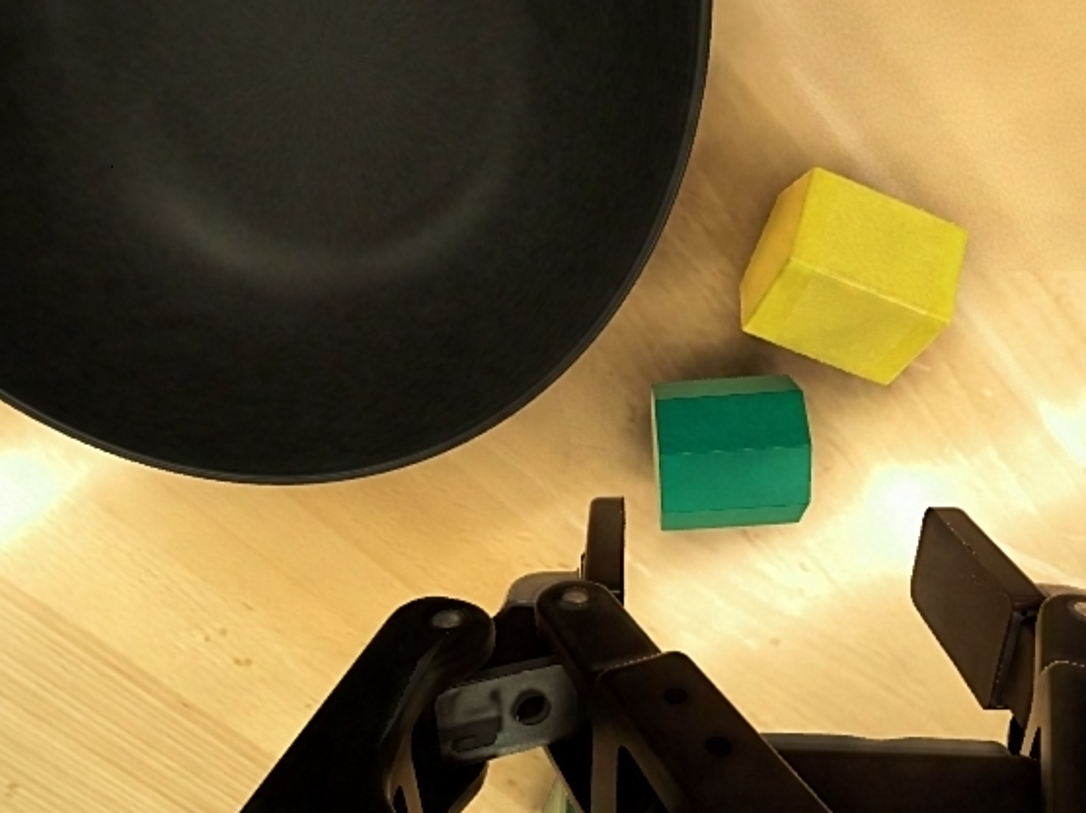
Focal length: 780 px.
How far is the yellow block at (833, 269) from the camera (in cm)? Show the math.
Physical size ~ 5.0 cm
Edge pixels: (760, 239), (951, 319)
Apparent size = sqrt((951 - 760)**2 + (319 - 239)**2) = 207 px
Distance = focal length * physical size / apparent size = 780 * 5.0 / 207 = 18.8 cm
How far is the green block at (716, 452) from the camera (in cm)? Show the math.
Physical size ~ 3.8 cm
Edge pixels: (653, 457), (810, 447)
Apparent size = sqrt((810 - 653)**2 + (457 - 447)**2) = 157 px
Distance = focal length * physical size / apparent size = 780 * 3.8 / 157 = 18.9 cm
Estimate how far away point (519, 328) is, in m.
0.177
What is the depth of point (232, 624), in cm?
25.0
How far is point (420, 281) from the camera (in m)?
0.200
